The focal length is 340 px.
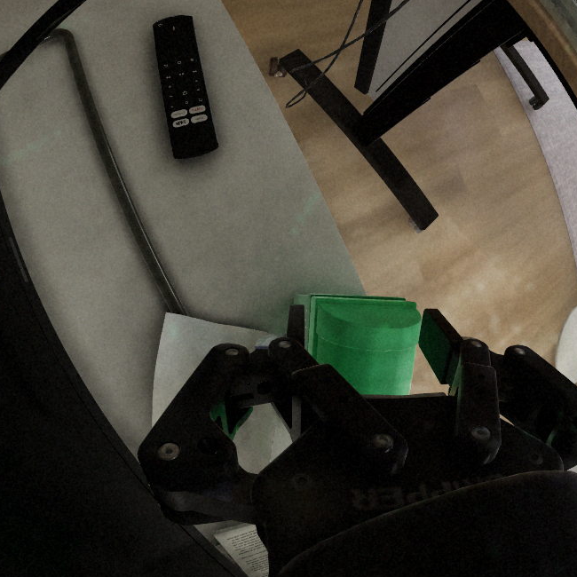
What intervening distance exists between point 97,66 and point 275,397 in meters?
0.339

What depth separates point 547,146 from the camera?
42.76 inches

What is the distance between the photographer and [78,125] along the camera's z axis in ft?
0.808

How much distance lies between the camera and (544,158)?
1088 millimetres

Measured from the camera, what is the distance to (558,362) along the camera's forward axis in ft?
3.837

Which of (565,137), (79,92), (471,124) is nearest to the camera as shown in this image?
(79,92)

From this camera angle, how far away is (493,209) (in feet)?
3.413

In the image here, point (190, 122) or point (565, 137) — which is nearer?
point (190, 122)

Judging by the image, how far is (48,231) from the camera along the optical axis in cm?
24.9

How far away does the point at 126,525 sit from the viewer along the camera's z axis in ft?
0.578

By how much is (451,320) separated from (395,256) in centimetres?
30.5

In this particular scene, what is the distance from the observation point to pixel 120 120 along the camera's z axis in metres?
0.254

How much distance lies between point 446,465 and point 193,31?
1.162 ft

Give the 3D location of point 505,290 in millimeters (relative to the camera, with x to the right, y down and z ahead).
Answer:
(807, 4, 1077)

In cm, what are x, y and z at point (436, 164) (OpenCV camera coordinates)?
(47.9, -40.9, 98.1)

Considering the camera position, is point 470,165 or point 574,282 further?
point 574,282

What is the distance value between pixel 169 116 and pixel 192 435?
0.260m
